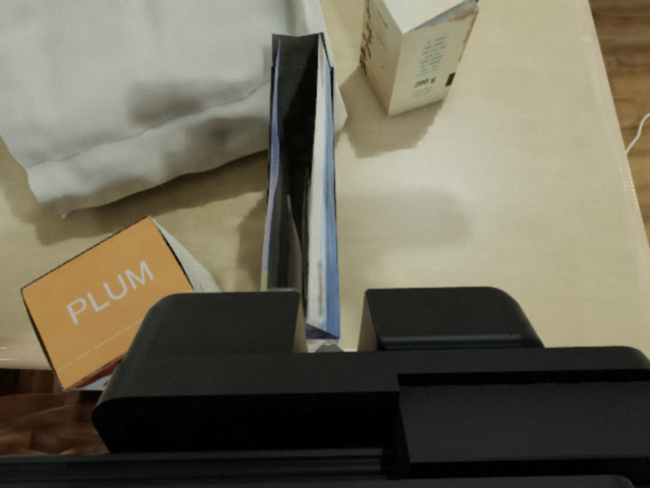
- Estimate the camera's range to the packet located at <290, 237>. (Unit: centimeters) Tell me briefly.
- The packet located at <290, 237> has a depth from the camera of 27.8 cm.
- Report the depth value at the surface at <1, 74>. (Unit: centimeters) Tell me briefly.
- Seen from the camera, the surface at <1, 74> lies at a depth of 32.9 cm.
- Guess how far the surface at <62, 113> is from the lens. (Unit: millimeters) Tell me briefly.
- Relative to the camera, the surface at <62, 113> sits at a depth of 328 mm.
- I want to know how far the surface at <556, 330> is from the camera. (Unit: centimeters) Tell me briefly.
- The range from the camera to the surface at <556, 330> is 35.2 cm.
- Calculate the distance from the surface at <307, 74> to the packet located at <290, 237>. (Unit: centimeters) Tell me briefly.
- Between the surface at <307, 74> and the packet located at <290, 237>, the distance is 12.2 cm.
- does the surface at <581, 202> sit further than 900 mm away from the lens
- No.
